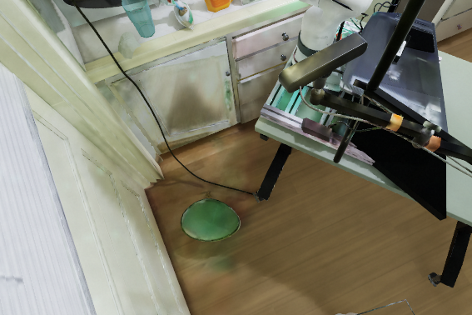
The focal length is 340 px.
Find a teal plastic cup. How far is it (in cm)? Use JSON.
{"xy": [141, 23], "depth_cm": 123.0}
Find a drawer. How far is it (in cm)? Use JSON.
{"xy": [455, 22], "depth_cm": 214.7}
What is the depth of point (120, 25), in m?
1.32
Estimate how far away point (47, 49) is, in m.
0.97
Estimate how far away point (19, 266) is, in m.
0.57
